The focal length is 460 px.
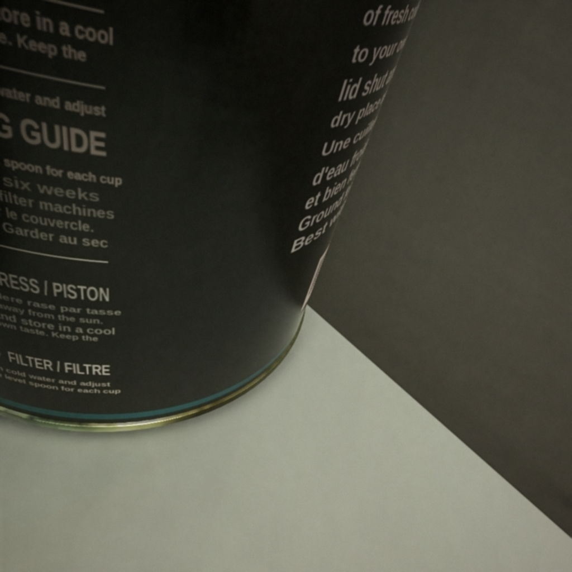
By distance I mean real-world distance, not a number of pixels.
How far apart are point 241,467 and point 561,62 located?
184 millimetres

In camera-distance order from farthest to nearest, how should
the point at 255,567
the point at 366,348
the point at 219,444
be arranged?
the point at 366,348 > the point at 219,444 > the point at 255,567

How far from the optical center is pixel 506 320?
218mm

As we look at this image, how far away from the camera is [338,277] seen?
286mm

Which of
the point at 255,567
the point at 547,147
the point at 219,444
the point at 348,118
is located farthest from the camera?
the point at 547,147

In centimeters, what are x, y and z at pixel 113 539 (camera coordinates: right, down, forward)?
(-4.9, 7.2, 13.1)

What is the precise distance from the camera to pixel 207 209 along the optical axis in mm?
104

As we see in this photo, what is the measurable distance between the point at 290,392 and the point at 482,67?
15.3 centimetres

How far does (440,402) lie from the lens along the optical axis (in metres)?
0.264

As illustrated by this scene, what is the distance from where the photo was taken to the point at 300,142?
106 millimetres

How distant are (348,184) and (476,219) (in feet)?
0.312

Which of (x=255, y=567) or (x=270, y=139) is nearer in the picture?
(x=270, y=139)

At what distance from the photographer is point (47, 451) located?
144mm

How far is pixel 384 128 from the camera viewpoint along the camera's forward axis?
0.227m

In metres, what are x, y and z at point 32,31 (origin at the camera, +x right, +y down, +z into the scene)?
(-0.041, -0.041, 0.074)

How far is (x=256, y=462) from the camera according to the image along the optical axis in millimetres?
158

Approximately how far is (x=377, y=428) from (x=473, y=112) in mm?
137

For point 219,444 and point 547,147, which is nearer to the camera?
point 219,444

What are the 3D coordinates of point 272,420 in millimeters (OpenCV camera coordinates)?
(-5, 50, 171)

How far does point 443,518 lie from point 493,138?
0.150 m

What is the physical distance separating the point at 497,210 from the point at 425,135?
4.8 cm

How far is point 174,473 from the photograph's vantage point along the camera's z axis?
149 mm

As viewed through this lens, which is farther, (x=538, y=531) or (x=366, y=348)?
(x=366, y=348)
